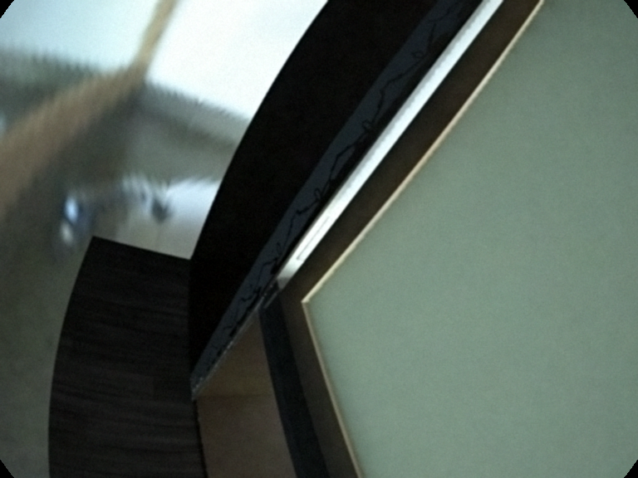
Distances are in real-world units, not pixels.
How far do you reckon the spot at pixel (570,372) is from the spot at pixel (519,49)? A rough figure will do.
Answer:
~35 cm.
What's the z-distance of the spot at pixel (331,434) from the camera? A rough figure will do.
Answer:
~31 cm.
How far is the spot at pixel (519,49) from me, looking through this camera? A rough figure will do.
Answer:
~20 cm.
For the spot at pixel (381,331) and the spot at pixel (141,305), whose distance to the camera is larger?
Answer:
The spot at pixel (141,305).
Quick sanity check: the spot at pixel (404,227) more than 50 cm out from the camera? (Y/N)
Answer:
N.
